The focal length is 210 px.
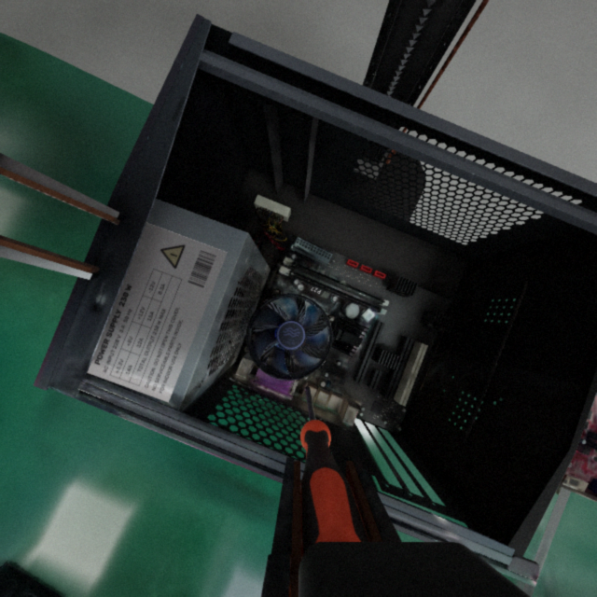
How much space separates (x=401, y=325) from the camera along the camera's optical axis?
292 mm

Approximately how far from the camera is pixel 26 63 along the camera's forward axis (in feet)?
1.053

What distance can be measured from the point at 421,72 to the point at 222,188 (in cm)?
58.2

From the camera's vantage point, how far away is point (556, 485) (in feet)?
0.463

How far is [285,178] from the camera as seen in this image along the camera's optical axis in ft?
0.982

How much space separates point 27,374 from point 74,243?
0.646ft

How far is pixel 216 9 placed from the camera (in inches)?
44.23

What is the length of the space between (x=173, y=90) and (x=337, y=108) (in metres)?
0.115

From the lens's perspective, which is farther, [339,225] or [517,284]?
[339,225]

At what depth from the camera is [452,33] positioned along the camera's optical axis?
0.387 meters

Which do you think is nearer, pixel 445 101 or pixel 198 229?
pixel 198 229

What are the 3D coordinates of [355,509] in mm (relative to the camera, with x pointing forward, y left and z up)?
(77, -21, -77)

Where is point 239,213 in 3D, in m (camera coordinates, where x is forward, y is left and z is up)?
(0.308, 0.086, 0.124)

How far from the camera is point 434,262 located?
0.311 m

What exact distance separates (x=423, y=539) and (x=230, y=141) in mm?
387

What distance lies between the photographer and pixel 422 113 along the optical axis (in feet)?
0.494

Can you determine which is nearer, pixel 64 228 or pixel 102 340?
pixel 102 340
